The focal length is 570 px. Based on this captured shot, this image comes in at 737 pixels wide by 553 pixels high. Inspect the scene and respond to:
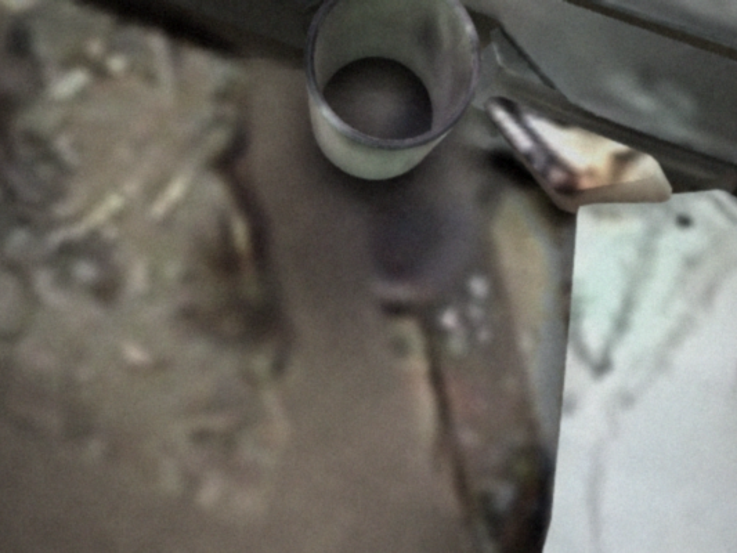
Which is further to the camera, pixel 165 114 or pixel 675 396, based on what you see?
pixel 165 114

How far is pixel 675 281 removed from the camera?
0.124 m

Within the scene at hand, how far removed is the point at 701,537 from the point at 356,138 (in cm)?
9.5

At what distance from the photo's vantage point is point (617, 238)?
12.8 cm

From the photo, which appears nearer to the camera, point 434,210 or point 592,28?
point 592,28

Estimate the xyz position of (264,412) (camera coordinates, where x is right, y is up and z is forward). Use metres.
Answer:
(-0.030, -0.039, 0.161)

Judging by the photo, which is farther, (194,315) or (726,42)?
(194,315)

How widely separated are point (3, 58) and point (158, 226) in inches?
2.41

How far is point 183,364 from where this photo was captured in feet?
0.521

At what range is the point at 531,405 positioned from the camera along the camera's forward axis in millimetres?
166

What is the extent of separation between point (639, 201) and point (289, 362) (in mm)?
99

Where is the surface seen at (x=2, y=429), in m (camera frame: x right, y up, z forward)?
(-0.102, -0.043, 0.156)

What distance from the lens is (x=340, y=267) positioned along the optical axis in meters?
0.161

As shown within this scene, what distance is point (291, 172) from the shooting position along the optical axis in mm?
159

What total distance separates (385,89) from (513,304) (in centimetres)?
7.1

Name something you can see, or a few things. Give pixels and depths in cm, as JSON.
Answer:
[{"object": "small angular fragment", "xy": [584, 181], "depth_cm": 12.7}, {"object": "hollow cylinder", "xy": [443, 62], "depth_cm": 13.7}]

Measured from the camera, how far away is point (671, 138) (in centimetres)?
13.1

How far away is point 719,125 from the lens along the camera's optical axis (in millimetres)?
129
